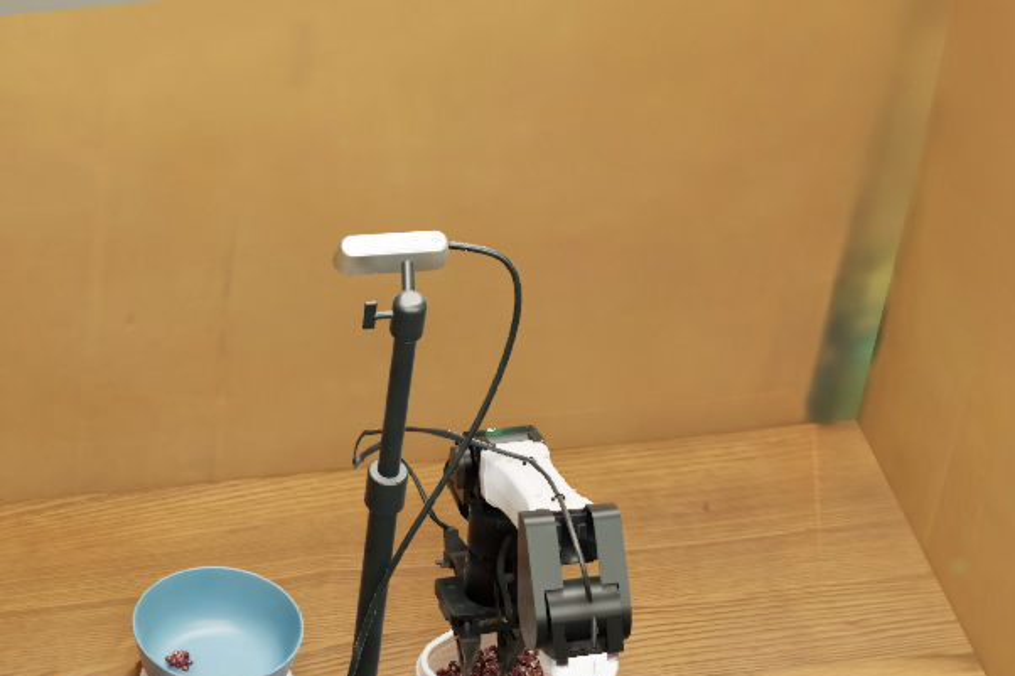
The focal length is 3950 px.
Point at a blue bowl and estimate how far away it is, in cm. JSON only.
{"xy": [189, 609], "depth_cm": 395.7}
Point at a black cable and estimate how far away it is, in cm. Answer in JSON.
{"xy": [496, 253], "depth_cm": 307.9}
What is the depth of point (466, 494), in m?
3.76
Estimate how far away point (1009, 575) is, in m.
4.05
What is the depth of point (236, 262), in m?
4.00
